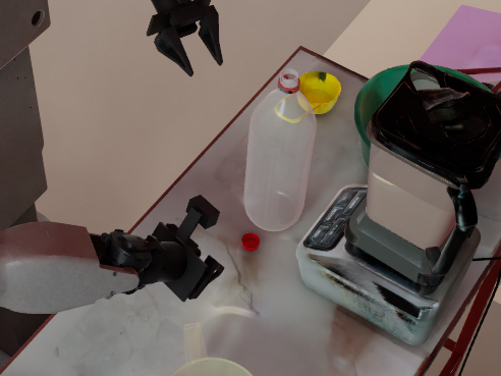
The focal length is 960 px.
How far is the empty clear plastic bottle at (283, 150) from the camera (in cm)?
147.7
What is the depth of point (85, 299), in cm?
125.2
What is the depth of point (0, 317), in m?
2.12
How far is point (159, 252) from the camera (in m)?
1.33
